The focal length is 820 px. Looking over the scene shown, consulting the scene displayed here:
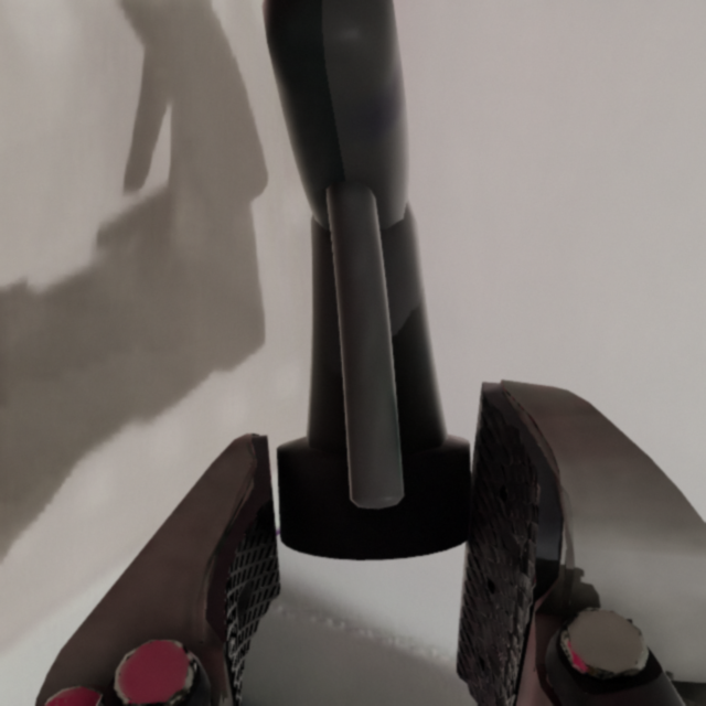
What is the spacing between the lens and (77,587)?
198mm

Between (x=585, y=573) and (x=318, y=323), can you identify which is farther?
(x=318, y=323)

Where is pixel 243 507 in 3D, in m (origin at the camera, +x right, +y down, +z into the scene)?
(-0.015, 0.021, 0.110)

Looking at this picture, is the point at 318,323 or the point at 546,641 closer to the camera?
the point at 546,641

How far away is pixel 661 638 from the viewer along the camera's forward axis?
8.7 centimetres

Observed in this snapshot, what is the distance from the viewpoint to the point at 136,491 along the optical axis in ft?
0.658

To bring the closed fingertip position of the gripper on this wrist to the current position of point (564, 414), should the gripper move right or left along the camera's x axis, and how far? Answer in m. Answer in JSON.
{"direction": "right", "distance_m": 0.022}

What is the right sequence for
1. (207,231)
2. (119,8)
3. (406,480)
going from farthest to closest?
(207,231) → (119,8) → (406,480)

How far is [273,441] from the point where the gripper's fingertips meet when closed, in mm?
111

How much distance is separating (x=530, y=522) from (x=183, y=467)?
0.135 m

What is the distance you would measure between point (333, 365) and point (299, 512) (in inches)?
0.85

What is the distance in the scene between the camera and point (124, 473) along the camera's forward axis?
0.636ft

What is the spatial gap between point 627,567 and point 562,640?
12 mm

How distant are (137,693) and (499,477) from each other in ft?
0.158

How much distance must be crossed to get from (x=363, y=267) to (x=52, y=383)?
9.5cm

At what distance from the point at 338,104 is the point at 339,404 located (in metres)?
0.046

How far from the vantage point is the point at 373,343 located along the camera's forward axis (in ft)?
0.298

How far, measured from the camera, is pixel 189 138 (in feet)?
0.568

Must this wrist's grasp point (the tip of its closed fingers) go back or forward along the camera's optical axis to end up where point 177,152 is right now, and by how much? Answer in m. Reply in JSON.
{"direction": "forward", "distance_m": 0.038}

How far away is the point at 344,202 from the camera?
0.307ft

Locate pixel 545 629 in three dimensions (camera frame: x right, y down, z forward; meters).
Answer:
(0.020, 0.029, 0.085)

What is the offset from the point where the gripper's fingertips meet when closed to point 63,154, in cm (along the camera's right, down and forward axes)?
(-5.4, -5.0, 1.3)

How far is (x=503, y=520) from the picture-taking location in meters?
0.103

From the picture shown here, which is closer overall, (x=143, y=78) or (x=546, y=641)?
(x=546, y=641)

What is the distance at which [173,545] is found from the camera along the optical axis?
0.105 m

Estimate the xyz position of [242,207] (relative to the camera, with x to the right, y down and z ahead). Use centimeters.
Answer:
(-2.7, -3.5, 20.0)

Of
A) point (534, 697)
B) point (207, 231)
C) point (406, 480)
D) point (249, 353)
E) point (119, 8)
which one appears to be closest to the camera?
point (534, 697)
